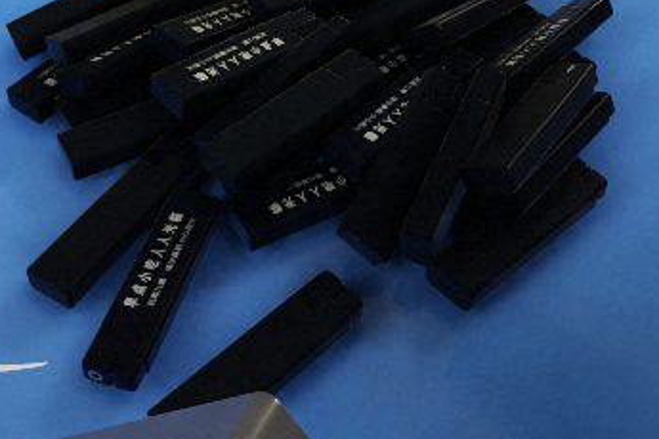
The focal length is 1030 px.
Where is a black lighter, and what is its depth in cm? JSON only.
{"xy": [287, 323], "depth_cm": 33.5}
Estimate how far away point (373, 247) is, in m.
0.354
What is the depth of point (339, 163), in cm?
38.0
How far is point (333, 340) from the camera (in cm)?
33.6
